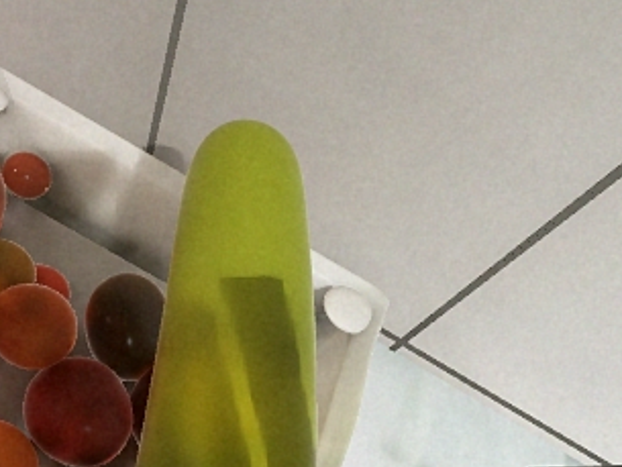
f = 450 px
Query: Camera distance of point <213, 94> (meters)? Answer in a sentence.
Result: The z-distance from the camera to point <213, 94> is 0.429 m.
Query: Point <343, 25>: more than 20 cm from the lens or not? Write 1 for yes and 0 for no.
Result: 1
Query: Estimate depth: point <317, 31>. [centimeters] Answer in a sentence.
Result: The z-distance from the camera to point <317, 31> is 38.2 cm.
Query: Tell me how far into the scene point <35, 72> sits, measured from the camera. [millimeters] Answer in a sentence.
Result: From the lens, point <35, 72> is about 464 mm away.
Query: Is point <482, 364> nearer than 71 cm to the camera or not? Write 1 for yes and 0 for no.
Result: 1
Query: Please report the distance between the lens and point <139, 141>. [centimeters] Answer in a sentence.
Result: The distance between the lens and point <139, 141> is 47.6 cm.
